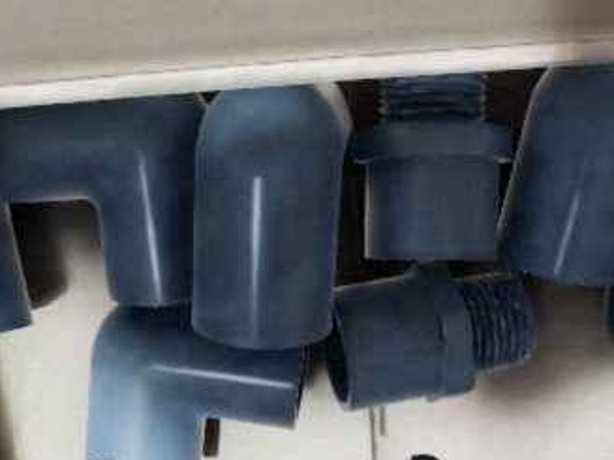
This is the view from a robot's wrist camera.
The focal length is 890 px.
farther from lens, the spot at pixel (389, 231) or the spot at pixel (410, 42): the spot at pixel (389, 231)
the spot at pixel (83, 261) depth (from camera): 20.1 cm
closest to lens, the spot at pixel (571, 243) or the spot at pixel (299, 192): the spot at pixel (299, 192)
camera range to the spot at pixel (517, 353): 18.4 cm
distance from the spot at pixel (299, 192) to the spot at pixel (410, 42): 5.0 cm
